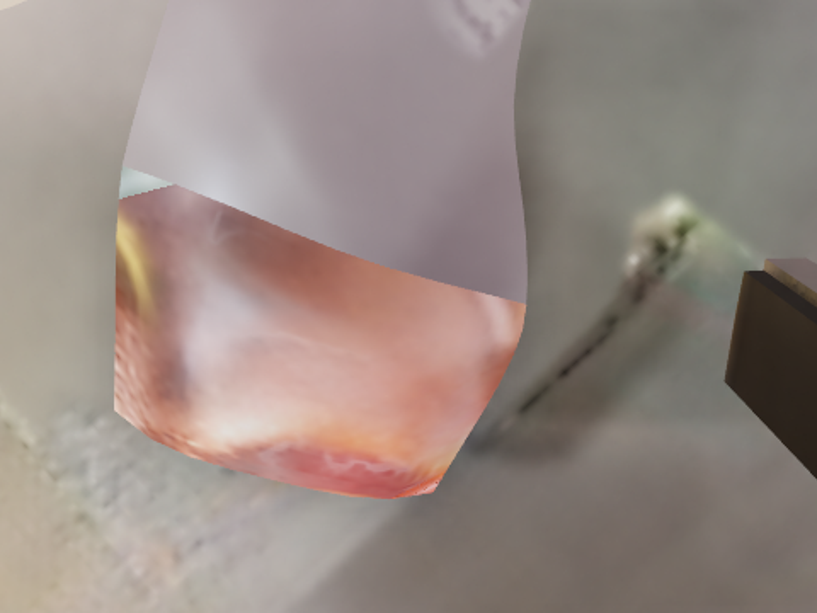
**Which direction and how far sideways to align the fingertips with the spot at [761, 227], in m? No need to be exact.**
The side offset from the fingertips to the spot at [761, 227] works out to 0.09 m right.

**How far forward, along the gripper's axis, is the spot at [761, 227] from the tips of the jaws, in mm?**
The along-axis distance from the fingertips to the spot at [761, 227] works out to 91 mm.

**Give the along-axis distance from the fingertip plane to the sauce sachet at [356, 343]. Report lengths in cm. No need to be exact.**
Along the tool axis, the sauce sachet at [356, 343] sits beyond the tool tip by 5 cm.

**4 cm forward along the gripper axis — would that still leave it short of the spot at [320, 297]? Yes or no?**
Yes.

